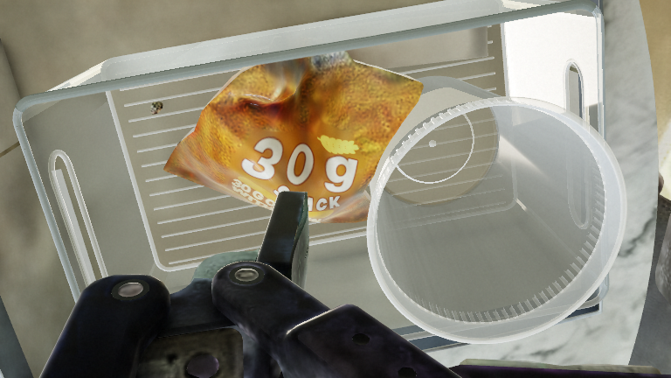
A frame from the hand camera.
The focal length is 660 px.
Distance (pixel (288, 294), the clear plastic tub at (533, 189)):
28.8 centimeters
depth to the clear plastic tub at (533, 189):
36.9 centimeters
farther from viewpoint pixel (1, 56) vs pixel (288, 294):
pixel (1, 56)
